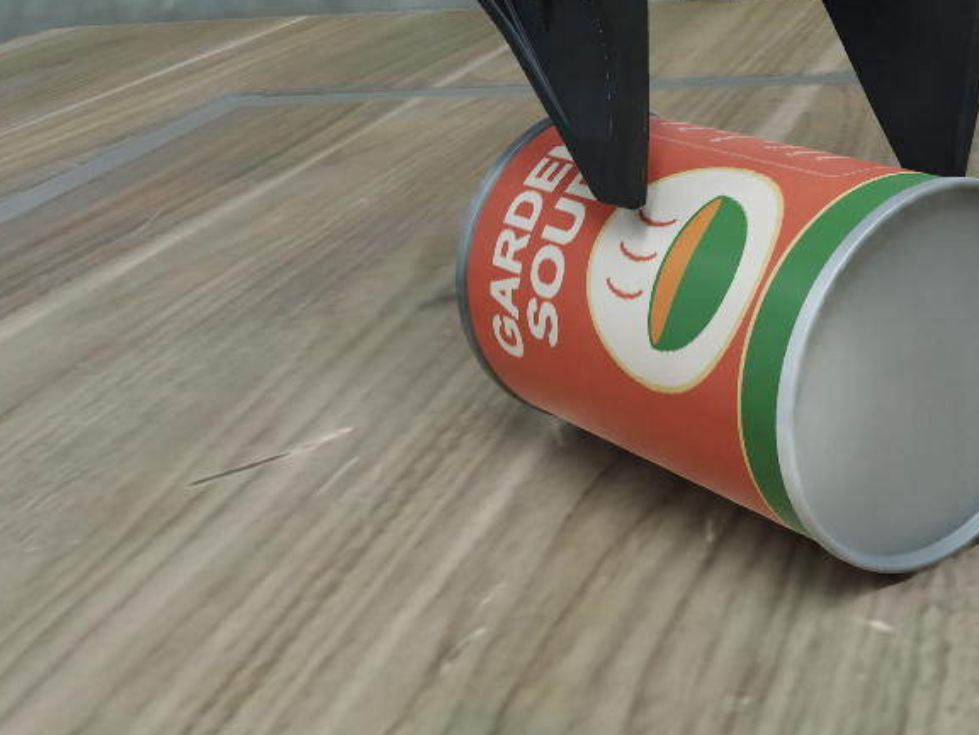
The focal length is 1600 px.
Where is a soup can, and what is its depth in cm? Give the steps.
Pixel: (918, 354)
Endpoints: (725, 497), (796, 146)
Span in the image = sqrt((796 - 725)^2 + (497 - 146)^2) = 358 px
Physical span: about 6.2 cm
Distance from the camera = focal length * physical span / span in the image = 1600 * 6.2 / 358 = 27.7 cm
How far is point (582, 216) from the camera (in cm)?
29.2
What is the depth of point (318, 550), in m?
0.302
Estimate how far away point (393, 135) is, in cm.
62.7
